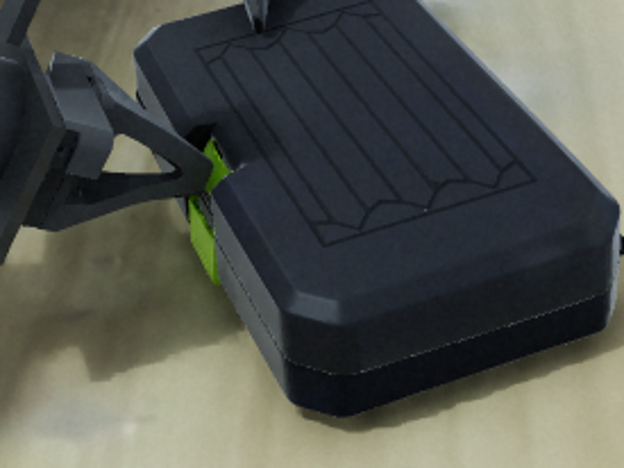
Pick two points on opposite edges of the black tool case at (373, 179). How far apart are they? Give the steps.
Real span ≈ 16.7 cm
Endpoints: (191, 242), (544, 122)
Span in pixels = √((544 - 191)² + (242 - 122)²) = 373 px
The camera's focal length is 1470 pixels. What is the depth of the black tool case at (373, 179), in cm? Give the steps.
Depth = focal length × real span / span in pixels = 1470 × 16.7 / 373 = 65.8 cm
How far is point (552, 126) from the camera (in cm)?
74.9
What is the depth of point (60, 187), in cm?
60.5
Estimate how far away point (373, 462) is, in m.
0.576
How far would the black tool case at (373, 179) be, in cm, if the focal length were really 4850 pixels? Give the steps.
Depth = focal length × real span / span in pixels = 4850 × 16.7 / 373 = 217.1 cm
